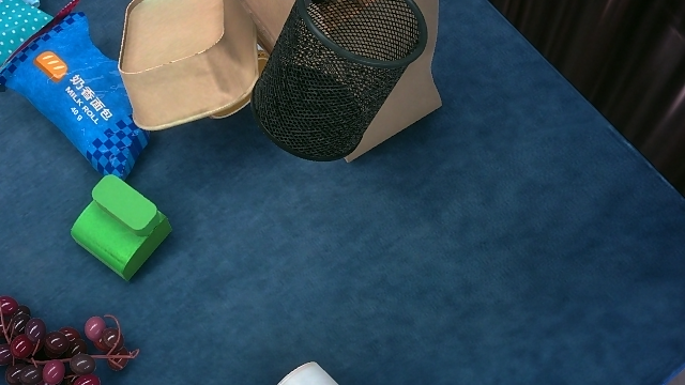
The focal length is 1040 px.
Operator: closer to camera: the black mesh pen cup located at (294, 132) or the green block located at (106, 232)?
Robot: black mesh pen cup
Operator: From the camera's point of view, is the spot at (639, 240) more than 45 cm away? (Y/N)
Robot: Y
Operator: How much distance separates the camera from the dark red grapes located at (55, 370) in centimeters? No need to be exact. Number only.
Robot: 87
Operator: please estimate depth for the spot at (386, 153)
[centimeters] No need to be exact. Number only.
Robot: 98
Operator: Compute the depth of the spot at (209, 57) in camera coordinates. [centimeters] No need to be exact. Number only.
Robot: 86
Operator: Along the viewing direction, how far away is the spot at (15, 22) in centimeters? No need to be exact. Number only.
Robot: 101
